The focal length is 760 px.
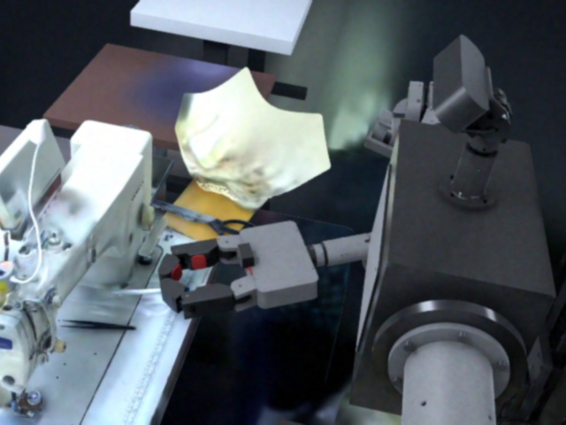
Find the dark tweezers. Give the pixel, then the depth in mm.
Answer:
(96, 324), 1342 mm

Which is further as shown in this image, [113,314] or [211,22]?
[211,22]

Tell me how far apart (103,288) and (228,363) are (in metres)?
0.910

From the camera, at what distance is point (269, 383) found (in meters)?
2.248

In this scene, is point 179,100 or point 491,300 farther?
point 179,100

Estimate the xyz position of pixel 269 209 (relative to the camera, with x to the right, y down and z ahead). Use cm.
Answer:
(-5.3, -1.2, 290.8)

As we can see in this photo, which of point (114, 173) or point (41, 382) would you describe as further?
point (114, 173)

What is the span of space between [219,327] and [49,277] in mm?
1110

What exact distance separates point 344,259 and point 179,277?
0.311 m

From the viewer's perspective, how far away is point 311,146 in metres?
1.870

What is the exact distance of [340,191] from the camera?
308.6cm

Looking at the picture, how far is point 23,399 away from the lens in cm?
115.6

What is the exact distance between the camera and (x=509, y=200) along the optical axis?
3.056ft

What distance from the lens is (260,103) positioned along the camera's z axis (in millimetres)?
1890

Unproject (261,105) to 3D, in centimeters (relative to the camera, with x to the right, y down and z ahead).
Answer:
(-5.4, -26.5, 187.7)

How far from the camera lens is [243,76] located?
2.059 meters

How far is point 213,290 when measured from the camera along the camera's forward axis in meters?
1.335

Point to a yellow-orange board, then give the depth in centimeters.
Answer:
(221, 207), 165.5 centimeters

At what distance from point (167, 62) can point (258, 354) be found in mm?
888
